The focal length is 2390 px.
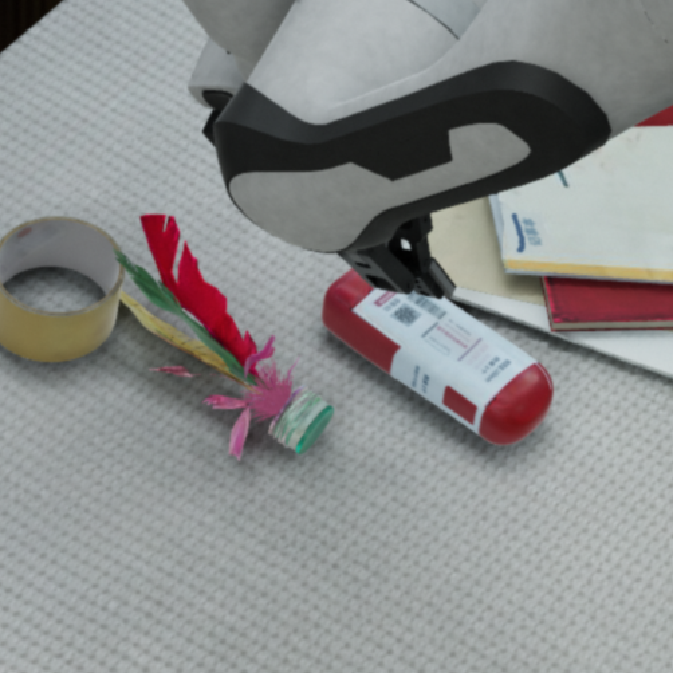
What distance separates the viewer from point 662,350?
5.152 feet

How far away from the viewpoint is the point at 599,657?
1.426m

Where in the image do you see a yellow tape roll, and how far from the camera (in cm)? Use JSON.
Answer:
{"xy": [55, 329], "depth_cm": 149.3}

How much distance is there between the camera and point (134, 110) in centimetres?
167.3

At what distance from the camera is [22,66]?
168.9cm

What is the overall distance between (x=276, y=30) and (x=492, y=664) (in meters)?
0.432

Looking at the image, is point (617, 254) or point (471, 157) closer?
point (471, 157)

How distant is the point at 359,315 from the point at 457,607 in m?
0.205

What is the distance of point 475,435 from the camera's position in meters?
1.523

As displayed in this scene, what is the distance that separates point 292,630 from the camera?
141.6 cm

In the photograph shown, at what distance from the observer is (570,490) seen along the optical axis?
4.931ft

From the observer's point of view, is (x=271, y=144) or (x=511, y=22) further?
(x=271, y=144)

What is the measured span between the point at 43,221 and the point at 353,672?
359 millimetres

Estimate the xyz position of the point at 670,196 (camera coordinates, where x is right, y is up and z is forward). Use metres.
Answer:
(0.229, 0.096, 1.632)

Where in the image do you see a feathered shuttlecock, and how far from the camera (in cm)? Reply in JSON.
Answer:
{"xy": [299, 418], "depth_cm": 146.8}

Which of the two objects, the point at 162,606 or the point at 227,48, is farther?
the point at 162,606

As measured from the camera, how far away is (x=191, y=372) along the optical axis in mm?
1532

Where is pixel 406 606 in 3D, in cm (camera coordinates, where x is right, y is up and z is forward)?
(4.2, -16.3, 143.5)

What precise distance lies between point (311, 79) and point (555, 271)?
501 millimetres
